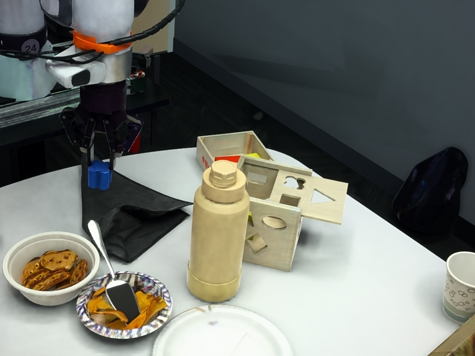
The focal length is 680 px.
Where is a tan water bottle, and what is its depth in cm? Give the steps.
Location: (208, 284)
Edges: (190, 241), (243, 247)
Span in pixels = √((243 − 190)² + (247 − 241)²) = 53 px
True span ≈ 8.8 cm
Distance = focal length × true span ÷ span in pixels = 680 × 8.8 ÷ 53 = 112.9 cm
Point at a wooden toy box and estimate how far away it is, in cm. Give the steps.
Location: (284, 236)
Edges: (273, 268), (295, 166)
Span in pixels = √((295 − 273)² + (268 − 166)²) = 104 px
True span ≈ 19.5 cm
Distance = focal length × true span ÷ span in pixels = 680 × 19.5 ÷ 104 = 127.5 cm
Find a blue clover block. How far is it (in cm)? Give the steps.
Location: (100, 171)
Edges: (99, 160), (99, 189)
Span in pixels = 189 − 160 = 29 px
True span ≈ 4.9 cm
Distance = focal length × true span ÷ span in pixels = 680 × 4.9 ÷ 29 = 114.9 cm
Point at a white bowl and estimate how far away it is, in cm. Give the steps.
Location: (81, 245)
Edges: (24, 295), (75, 234)
Span in pixels = √((75 − 24)² + (295 − 234)²) = 80 px
True span ≈ 14.0 cm
Distance = focal length × true span ÷ span in pixels = 680 × 14.0 ÷ 80 = 119.0 cm
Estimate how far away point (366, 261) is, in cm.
129.7
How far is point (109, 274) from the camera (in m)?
1.147
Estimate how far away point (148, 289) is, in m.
1.150
